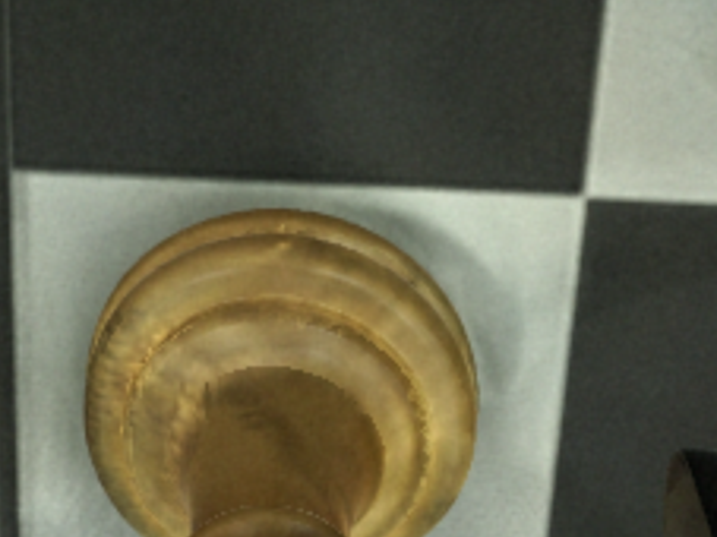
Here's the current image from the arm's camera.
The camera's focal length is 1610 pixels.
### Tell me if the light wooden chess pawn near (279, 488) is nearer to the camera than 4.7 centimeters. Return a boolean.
false

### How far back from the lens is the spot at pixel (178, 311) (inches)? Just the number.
4.3

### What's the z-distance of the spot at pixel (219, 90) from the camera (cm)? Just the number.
11.1

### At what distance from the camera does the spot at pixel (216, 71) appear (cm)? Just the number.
11.0

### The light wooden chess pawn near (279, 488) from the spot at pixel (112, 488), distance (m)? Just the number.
0.021

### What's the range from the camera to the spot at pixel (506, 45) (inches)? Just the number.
4.3

